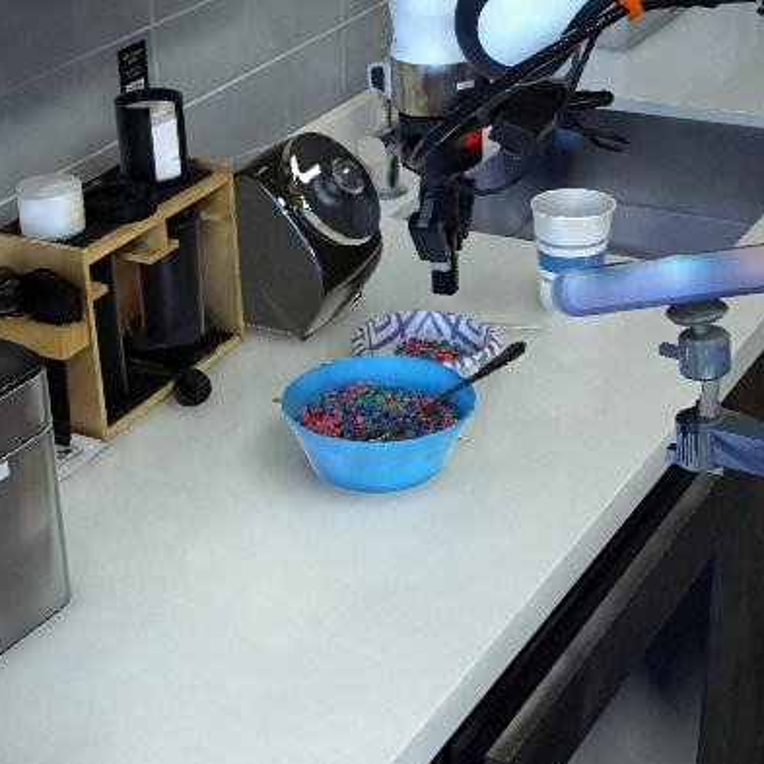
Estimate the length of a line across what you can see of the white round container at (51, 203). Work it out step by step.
Real span ~ 5.9 cm
Edge pixels: (19, 211), (83, 204)
Apparent span = sqrt((83 - 19)**2 + (211 - 204)**2) = 64 px
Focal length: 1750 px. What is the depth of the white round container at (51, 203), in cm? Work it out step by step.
Depth = focal length * real span / apparent span = 1750 * 5.9 / 64 = 161.3 cm
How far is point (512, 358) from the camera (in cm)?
158.5
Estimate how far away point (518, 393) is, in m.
1.71
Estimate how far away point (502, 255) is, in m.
2.01
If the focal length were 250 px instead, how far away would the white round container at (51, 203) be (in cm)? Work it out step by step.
Depth = focal length * real span / apparent span = 250 * 5.9 / 64 = 23.0 cm
